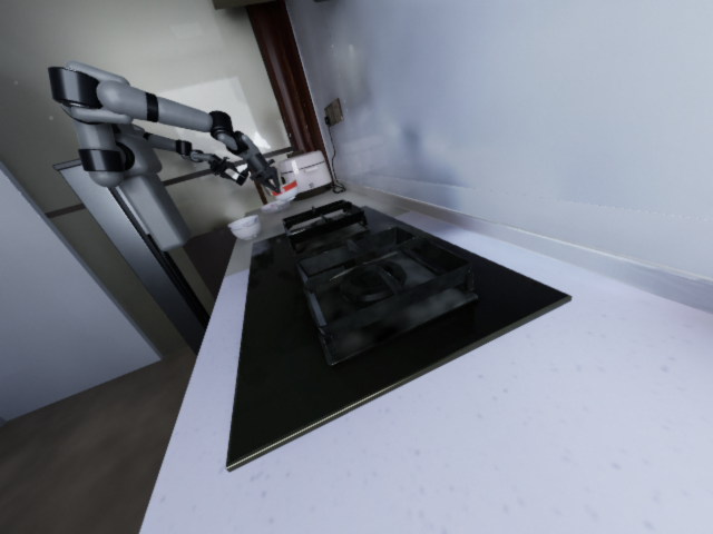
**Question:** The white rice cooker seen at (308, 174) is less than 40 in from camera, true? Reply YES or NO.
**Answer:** NO.

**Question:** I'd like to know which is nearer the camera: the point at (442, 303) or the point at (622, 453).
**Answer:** The point at (622, 453).

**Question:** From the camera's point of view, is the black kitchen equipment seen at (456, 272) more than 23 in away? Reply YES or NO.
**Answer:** NO.

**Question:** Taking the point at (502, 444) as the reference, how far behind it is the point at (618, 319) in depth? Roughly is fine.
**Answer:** 3 in.

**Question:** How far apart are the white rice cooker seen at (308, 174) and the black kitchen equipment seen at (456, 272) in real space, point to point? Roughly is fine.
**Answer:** 49 in.

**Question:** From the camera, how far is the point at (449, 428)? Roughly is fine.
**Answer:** 9 in.

